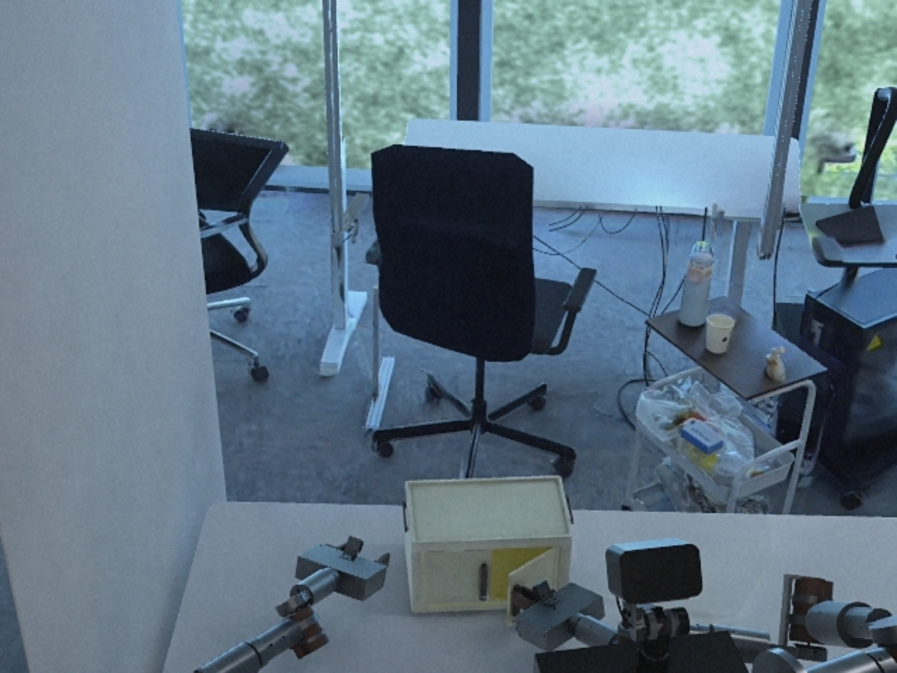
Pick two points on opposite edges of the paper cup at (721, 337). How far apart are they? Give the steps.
True size: about 11.4 cm
Edge pixels: (721, 311), (721, 352)
Size in pixels = 352 - 311 = 41 px
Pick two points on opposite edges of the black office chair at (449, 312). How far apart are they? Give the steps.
True size: about 57.7 cm
Edge pixels: (379, 308), (574, 321)
Size in pixels = sqrt((574 - 379)^2 + (321 - 308)^2) = 195 px
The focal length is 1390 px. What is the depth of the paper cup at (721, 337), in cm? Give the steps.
Depth = focal length * true size / size in pixels = 1390 * 11.4 / 41 = 386.5 cm
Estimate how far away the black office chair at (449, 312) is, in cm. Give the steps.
Depth = focal length * true size / size in pixels = 1390 * 57.7 / 195 = 411.3 cm
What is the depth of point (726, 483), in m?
3.80
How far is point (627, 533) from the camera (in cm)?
294.5
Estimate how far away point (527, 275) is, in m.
3.91
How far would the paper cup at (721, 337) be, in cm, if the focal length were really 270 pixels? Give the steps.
Depth = focal length * true size / size in pixels = 270 * 11.4 / 41 = 75.1 cm
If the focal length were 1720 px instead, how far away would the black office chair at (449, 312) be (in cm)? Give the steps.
Depth = focal length * true size / size in pixels = 1720 * 57.7 / 195 = 508.9 cm
